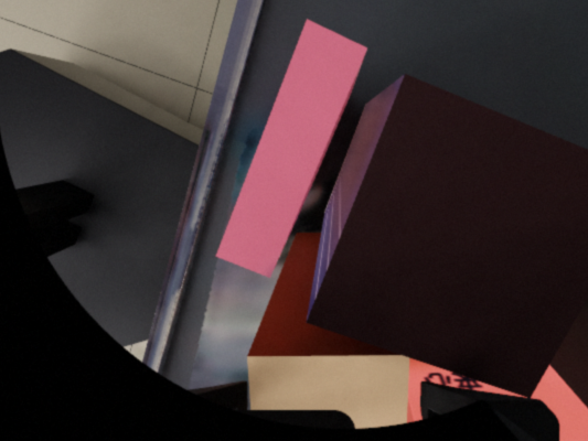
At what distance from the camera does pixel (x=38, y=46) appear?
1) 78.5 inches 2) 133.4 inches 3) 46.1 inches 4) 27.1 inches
3)
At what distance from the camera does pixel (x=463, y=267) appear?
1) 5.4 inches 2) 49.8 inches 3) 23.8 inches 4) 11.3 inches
1)
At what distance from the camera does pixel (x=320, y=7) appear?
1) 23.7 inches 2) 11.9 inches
2)
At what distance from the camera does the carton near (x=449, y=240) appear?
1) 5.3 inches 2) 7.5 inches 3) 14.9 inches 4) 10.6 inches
1)
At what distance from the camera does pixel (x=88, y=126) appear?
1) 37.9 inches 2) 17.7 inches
1)
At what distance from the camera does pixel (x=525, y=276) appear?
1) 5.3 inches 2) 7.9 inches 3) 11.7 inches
1)
